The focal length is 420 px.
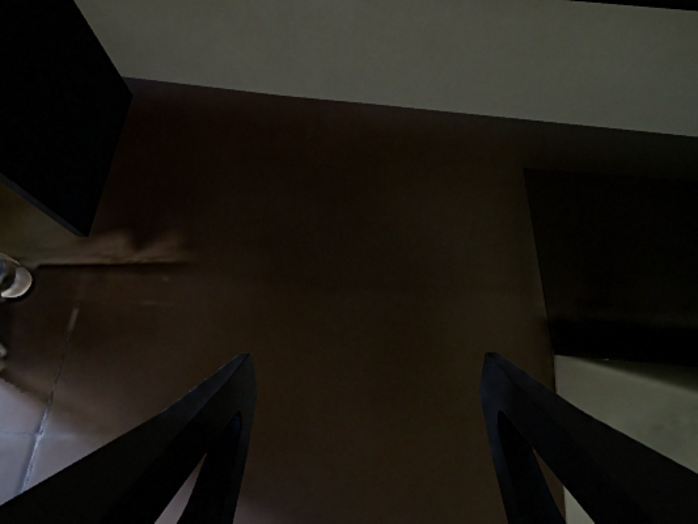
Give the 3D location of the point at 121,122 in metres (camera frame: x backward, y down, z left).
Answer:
(-1.169, -0.385, 0.628)

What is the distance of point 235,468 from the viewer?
3.84 inches

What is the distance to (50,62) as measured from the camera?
2.918 ft

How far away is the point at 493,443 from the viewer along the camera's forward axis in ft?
0.339

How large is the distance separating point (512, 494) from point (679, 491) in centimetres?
4.4

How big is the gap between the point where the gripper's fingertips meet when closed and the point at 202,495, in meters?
0.048

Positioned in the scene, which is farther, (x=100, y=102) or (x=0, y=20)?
(x=100, y=102)

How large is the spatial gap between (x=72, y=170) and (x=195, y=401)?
1115mm

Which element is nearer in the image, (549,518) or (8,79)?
(549,518)

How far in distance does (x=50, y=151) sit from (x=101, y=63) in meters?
0.303

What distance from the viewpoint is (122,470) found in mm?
60

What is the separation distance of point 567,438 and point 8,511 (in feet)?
0.261

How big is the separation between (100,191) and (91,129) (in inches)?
6.13

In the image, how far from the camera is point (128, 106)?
1.203m

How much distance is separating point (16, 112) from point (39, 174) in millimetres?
128

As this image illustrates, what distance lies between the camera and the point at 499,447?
0.324ft

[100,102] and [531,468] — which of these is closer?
[531,468]

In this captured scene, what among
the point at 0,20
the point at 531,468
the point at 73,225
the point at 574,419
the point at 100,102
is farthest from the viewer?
the point at 100,102

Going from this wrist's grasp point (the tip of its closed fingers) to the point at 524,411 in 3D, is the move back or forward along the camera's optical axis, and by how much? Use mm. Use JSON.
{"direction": "back", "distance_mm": 29}

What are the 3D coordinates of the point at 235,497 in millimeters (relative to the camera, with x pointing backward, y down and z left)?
(-98, 55, 26)

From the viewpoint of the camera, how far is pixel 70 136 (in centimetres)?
96.7

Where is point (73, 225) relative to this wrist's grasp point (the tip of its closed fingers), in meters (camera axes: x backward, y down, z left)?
(-0.889, -0.114, 0.655)

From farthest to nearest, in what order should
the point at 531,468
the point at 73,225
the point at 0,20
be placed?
the point at 73,225
the point at 0,20
the point at 531,468

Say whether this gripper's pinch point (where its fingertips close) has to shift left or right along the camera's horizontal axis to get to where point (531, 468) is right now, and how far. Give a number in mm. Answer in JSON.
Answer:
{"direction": "right", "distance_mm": 36}

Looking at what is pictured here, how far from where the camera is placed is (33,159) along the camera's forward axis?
2.828ft

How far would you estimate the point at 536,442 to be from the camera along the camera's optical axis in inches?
3.13

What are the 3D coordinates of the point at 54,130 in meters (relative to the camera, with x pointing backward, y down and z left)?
(-0.915, -0.284, 0.635)
